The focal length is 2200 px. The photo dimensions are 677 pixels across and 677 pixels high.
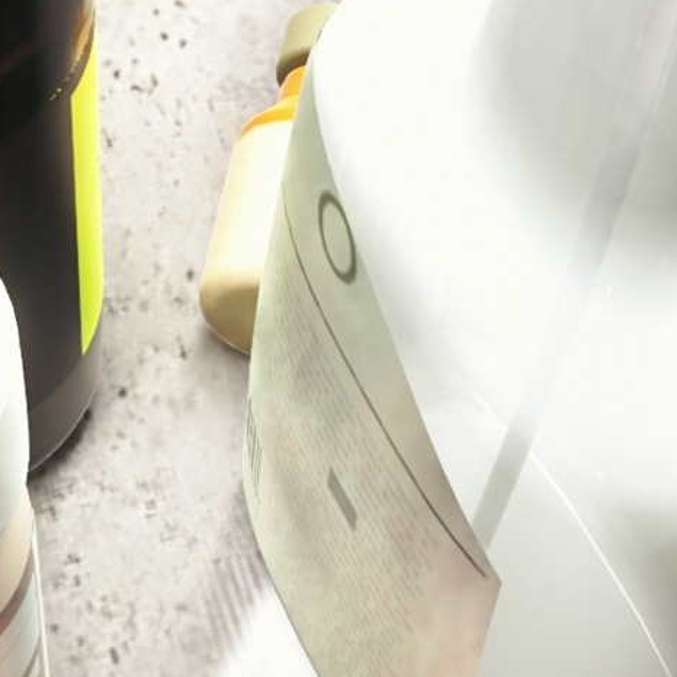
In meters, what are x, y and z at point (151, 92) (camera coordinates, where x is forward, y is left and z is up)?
(0.469, 0.040, 0.053)

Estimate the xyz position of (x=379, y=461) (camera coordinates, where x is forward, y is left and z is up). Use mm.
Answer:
(316, -6, -18)

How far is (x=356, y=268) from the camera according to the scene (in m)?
0.299

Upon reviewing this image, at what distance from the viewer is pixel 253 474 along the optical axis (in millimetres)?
391

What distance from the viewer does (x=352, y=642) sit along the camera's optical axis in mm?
361

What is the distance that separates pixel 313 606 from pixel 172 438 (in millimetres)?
63

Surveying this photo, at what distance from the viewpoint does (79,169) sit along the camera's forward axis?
0.355 metres

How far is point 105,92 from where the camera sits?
46.8cm

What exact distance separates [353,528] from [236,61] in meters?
0.166

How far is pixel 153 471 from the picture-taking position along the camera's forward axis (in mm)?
421

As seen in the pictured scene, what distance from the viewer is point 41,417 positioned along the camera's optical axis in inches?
15.77

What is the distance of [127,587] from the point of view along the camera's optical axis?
1.338 ft

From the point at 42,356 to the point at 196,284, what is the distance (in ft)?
0.218

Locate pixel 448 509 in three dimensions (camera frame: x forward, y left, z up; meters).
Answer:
(0.300, -0.015, -0.023)

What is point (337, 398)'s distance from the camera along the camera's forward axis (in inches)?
12.75

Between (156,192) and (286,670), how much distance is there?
10.9 centimetres
